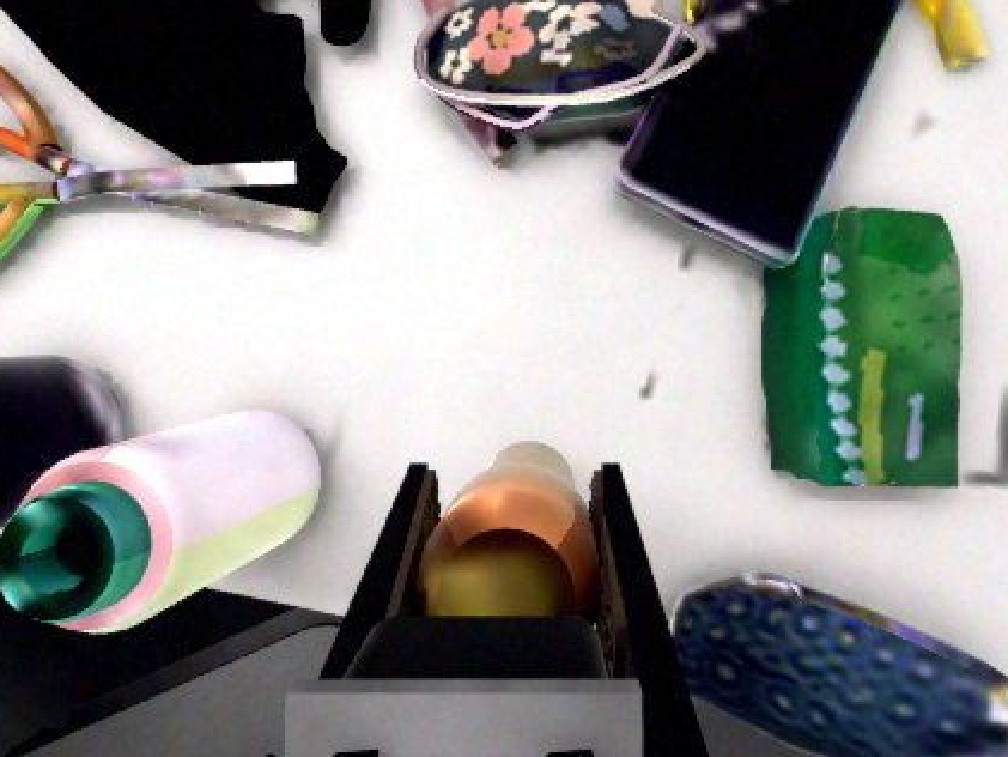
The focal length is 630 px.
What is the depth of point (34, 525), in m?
0.153
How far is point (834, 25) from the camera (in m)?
0.264
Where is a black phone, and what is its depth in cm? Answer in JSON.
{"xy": [774, 77], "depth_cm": 25.9}
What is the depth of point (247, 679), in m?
0.696
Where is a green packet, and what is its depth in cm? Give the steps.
Location: (851, 425)
Edges: (858, 485), (864, 208)
Size in pixels = √((864 − 858)² + (485 − 208)²) = 277 px
Physical size ≈ 10.5 cm
Depth = focal length × physical size ÷ size in pixels = 630 × 10.5 ÷ 277 = 23.9 cm
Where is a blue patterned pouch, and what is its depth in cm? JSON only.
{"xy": [939, 698], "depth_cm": 22.2}
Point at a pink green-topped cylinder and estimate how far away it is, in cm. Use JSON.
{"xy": [130, 561], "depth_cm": 15.6}
